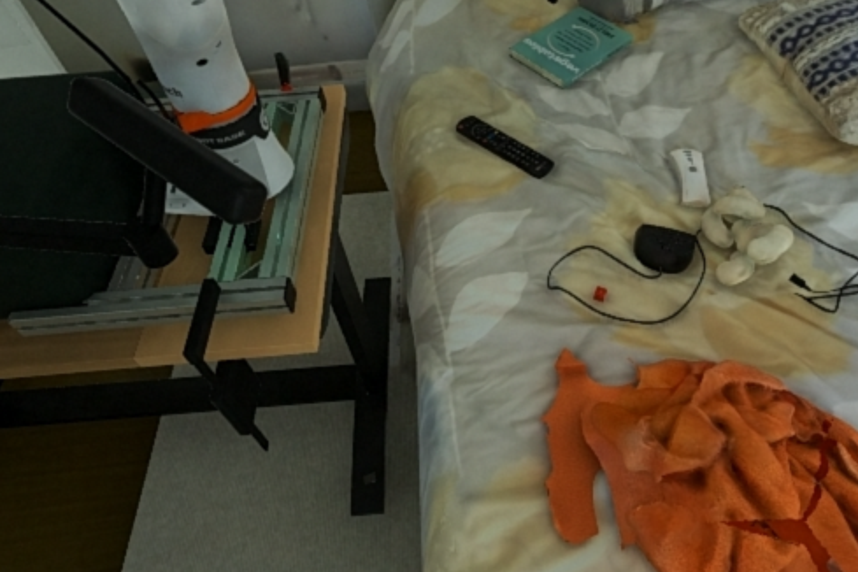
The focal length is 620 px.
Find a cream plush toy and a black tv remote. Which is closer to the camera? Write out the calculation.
Cream plush toy: pixel (741, 200), depth ≈ 97.5 cm
Black tv remote: pixel (504, 143), depth ≈ 115.8 cm
Comparison: 97.5 < 115.8
Closer to the camera: cream plush toy
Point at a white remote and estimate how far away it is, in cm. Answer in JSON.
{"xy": [688, 176], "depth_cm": 109.1}
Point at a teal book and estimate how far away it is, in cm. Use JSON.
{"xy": [567, 44], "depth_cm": 136.4}
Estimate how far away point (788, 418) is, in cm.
68.2
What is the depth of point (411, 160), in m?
1.182
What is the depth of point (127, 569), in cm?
134.1
